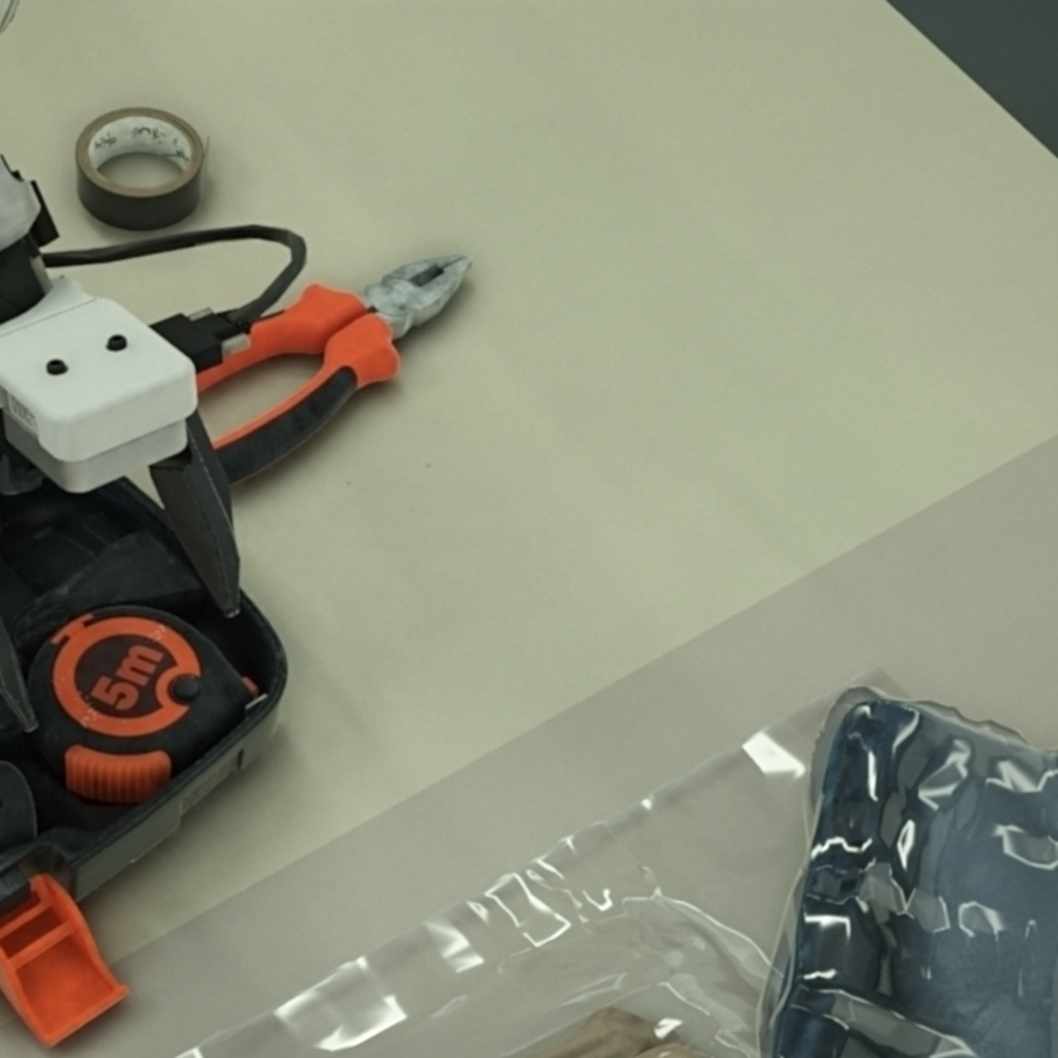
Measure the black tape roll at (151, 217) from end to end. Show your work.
Actual span ≈ 4.8 cm
Edge pixels: (76, 169), (207, 169)
Span in the image = 207 − 76 = 131 px
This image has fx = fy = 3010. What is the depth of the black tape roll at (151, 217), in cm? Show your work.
Distance = focal length × actual span ÷ span in the image = 3010 × 4.8 ÷ 131 = 110.3 cm
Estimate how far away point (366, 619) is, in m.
1.003
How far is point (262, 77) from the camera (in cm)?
115.7
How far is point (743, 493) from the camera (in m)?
1.051
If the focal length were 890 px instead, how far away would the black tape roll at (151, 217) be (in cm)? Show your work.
Distance = focal length × actual span ÷ span in the image = 890 × 4.8 ÷ 131 = 32.6 cm
